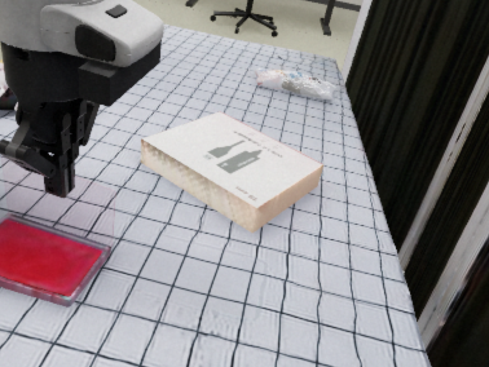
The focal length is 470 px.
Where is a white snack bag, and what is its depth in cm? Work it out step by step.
Location: (321, 91)
Edges: (254, 73), (333, 91)
Apparent size = sqrt((333 - 254)^2 + (91 - 73)^2) = 81 px
Real size ≈ 18.5 cm
Depth = focal length * real size / apparent size = 470 * 18.5 / 81 = 107.3 cm
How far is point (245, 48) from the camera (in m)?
1.273
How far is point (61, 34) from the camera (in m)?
0.335
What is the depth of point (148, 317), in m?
0.440
